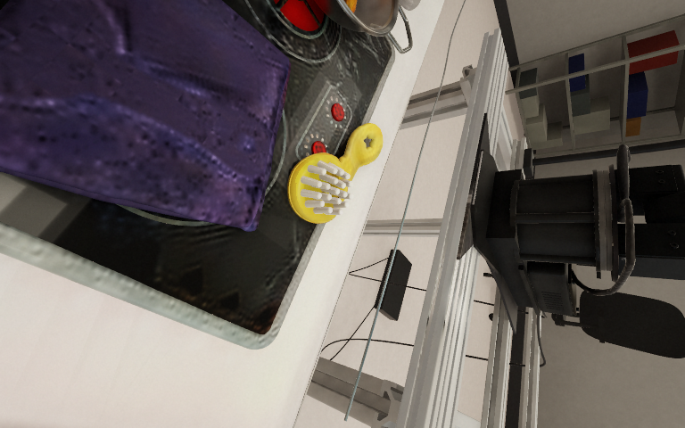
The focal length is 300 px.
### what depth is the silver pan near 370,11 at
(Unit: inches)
9.0

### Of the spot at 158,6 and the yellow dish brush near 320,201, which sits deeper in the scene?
yellow dish brush near 320,201

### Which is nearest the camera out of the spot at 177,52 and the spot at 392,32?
spot at 177,52

